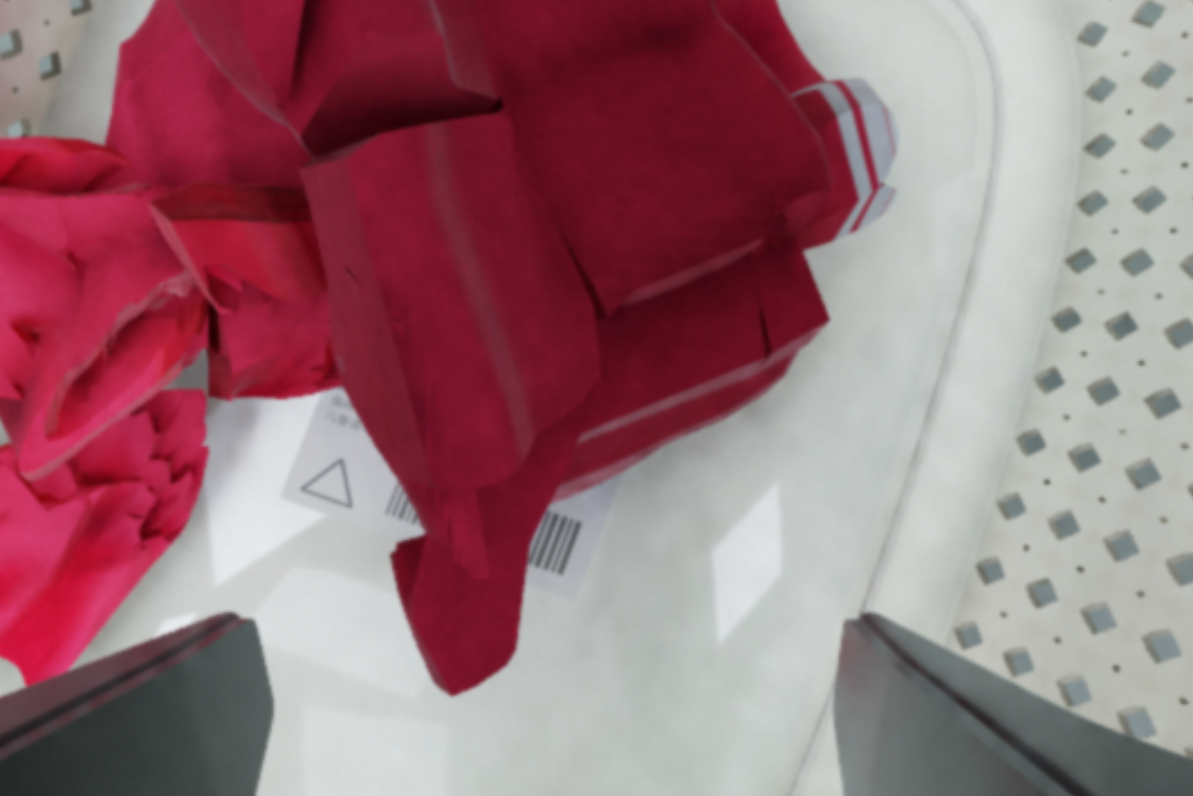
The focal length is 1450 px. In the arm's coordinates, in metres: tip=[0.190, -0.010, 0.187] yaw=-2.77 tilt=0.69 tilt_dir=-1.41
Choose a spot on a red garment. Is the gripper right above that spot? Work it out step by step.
Red garment: at (404, 207)
Where the gripper would land: (469, 484)
Offset right in the picture ≈ -0.011 m
Offset up in the picture ≈ 0.039 m
Picture right, in the arm's axes = (cos(yaw), sin(yaw)) = (cos(-2.77), sin(-2.77)) = (-0.932, -0.363)
Picture up, in the arm's axes = (-sin(yaw), cos(yaw)) = (0.363, -0.932)
Move = offset right × picture right + offset up × picture up = -0.011 × (-0.932, -0.363) + 0.039 × (0.363, -0.932) = (0.024, -0.032) m
New position = tip + move = (0.190, -0.010) + (0.024, -0.032) = (0.214, -0.042) m
Length of the move = √(0.024² + (-0.032)²) = 0.040 m
Lined up (within 0.02 m)? 0.040 ≥ 0.02, so no
